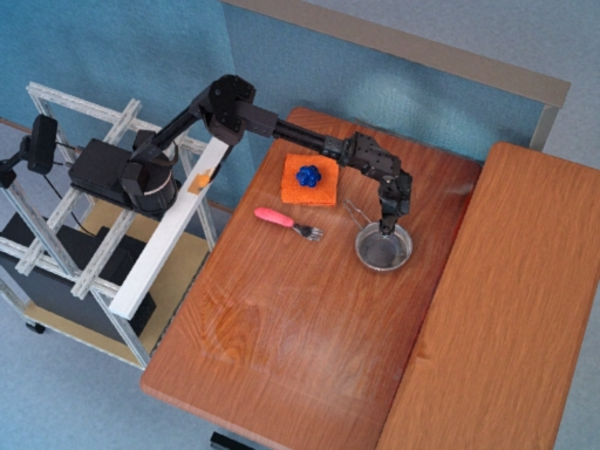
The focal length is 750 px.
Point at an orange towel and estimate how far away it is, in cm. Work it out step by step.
Location: (320, 196)
Edges: (282, 178), (337, 182)
Size in pixels = sqrt((337 - 282)^2 + (182 - 178)^2) = 55 px
True size: about 10.4 cm
Depth = focal length * true size / size in pixels = 750 * 10.4 / 55 = 141.8 cm
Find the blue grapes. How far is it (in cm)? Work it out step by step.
Location: (304, 176)
Edges: (300, 184), (317, 167)
Size in pixels = sqrt((317 - 300)^2 + (184 - 167)^2) = 24 px
True size: about 4.6 cm
Depth = focal length * true size / size in pixels = 750 * 4.6 / 24 = 143.7 cm
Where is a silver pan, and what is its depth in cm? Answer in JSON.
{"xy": [388, 253], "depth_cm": 134.4}
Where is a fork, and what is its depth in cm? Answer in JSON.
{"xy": [270, 216], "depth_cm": 138.1}
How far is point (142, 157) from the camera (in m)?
1.302
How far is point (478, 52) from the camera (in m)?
2.388
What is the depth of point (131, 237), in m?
1.905
